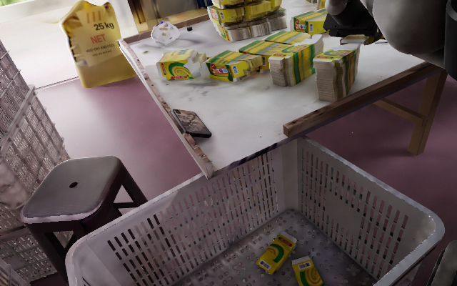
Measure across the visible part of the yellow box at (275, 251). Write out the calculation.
Actual span ≈ 5.8 cm
Endpoints: (269, 245), (285, 259)
Apparent span = sqrt((285 - 269)^2 + (259 - 245)^2) = 21 px
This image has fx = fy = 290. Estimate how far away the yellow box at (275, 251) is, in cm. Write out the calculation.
Distance = focal length * actual span / apparent span = 290 * 5.8 / 21 = 80.1 cm
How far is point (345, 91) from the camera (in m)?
0.81
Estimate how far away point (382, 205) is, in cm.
128.3
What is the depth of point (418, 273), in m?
0.56
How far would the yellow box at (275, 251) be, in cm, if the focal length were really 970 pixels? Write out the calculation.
Distance = focal length * actual span / apparent span = 970 * 5.8 / 21 = 267.9 cm
